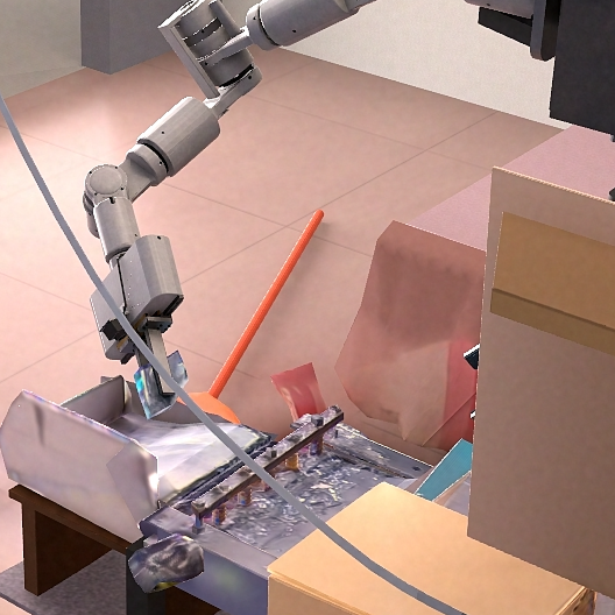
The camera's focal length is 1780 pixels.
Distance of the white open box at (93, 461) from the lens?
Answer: Roughly 2.17m.
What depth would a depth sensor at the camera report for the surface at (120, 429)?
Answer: Roughly 2.38m.
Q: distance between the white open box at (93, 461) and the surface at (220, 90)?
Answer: Roughly 0.60m.
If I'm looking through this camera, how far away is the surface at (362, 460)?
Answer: Roughly 2.24m.
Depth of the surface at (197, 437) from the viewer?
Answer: Roughly 2.29m.
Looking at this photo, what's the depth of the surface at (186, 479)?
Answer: Roughly 2.18m.
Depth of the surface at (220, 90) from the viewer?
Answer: Roughly 2.49m.
